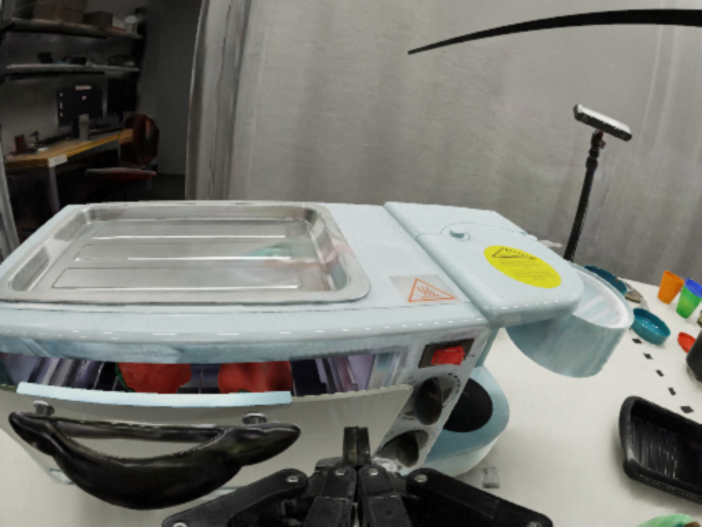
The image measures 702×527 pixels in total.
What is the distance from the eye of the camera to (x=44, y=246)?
166mm

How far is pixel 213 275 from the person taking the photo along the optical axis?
190 mm

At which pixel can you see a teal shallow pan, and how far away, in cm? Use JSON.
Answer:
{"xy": [647, 323], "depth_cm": 57.2}

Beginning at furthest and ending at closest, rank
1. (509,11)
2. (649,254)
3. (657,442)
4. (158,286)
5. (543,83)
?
(649,254) → (543,83) → (509,11) → (657,442) → (158,286)

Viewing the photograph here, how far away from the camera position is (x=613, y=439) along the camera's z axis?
12.09 inches

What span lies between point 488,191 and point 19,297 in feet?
3.70

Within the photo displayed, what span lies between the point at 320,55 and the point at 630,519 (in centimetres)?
120.4

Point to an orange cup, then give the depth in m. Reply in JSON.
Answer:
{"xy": [673, 282], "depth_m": 0.647}

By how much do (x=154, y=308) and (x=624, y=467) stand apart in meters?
0.49

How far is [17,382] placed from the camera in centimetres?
13.2

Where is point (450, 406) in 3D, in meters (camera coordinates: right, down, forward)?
(0.067, 0.096, 0.208)

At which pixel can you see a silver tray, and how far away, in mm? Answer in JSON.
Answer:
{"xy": [314, 249], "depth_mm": 240}

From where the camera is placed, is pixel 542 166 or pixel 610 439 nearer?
pixel 610 439

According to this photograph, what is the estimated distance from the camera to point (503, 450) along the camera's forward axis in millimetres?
306

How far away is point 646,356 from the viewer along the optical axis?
46.8 centimetres

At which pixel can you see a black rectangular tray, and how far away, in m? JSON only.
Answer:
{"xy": [646, 460], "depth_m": 0.266}

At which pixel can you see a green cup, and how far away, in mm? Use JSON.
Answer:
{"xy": [694, 301], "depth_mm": 582}

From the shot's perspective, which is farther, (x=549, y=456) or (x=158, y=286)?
(x=549, y=456)

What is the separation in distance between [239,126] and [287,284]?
3.221 ft

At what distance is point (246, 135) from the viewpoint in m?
1.00

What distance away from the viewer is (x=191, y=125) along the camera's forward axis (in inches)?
40.84

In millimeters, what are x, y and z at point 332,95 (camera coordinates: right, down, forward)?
(-56, -510, 946)
